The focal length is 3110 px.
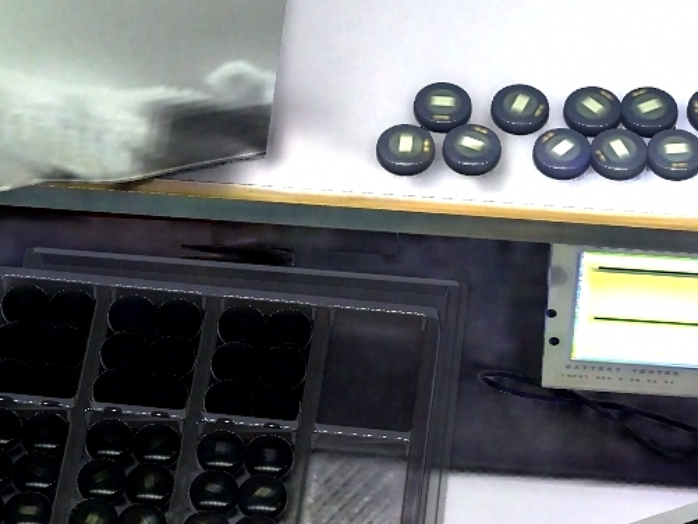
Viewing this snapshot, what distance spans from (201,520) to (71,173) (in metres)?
0.354

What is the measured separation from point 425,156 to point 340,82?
76mm

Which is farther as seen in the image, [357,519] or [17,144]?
[357,519]

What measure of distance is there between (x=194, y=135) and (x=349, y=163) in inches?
3.31

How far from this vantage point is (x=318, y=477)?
1959 millimetres

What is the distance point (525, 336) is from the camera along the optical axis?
2043 millimetres

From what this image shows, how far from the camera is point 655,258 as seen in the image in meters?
1.871

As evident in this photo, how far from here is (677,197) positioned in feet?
5.390

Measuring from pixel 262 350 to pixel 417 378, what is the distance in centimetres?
10.2

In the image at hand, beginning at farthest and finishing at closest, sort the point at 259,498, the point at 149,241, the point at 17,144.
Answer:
1. the point at 149,241
2. the point at 259,498
3. the point at 17,144

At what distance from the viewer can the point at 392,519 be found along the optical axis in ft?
6.363

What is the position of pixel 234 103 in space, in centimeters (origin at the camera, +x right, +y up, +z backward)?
(-6.1, 8.5, -167.6)

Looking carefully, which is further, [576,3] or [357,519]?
[357,519]

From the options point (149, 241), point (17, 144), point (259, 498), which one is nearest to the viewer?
point (17, 144)

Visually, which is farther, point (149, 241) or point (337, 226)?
point (149, 241)

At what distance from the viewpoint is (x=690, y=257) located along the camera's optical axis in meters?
1.868

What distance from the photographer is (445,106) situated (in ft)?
5.476

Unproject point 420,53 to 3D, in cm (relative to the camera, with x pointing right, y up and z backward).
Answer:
(3.9, 11.4, -170.6)

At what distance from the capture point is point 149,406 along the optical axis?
1.981 metres

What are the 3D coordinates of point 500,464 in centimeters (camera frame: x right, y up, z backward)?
(9.7, -12.9, -197.9)

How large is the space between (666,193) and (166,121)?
0.269 metres

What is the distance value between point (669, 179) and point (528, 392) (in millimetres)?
359

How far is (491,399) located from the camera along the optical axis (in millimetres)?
2011
